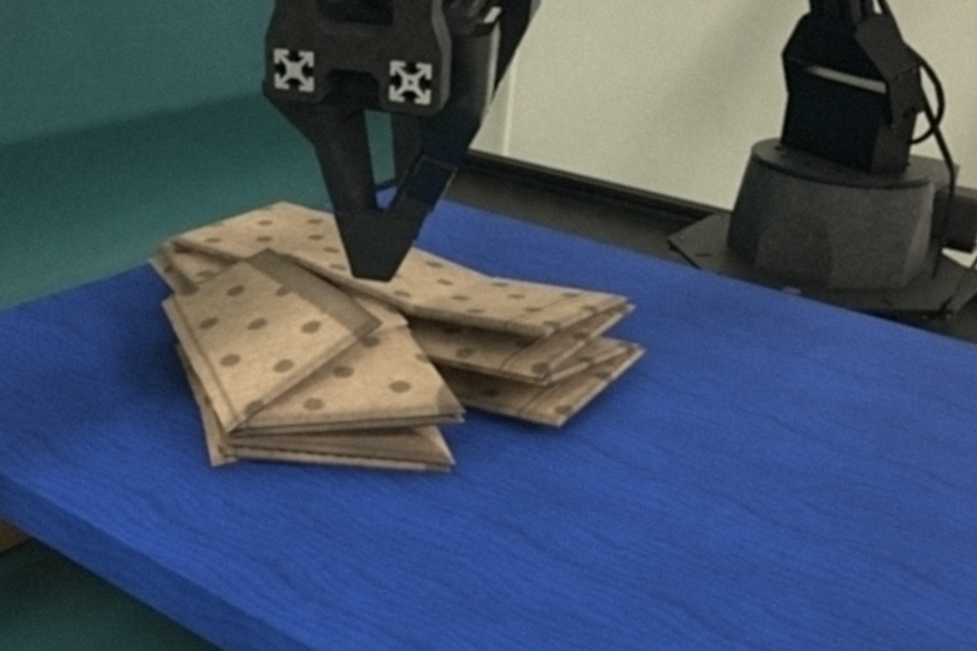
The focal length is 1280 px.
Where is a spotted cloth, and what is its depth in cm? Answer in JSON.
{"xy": [514, 348], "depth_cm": 54.1}
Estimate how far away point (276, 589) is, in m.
0.425
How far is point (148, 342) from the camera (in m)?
0.609
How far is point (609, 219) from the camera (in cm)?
114.3
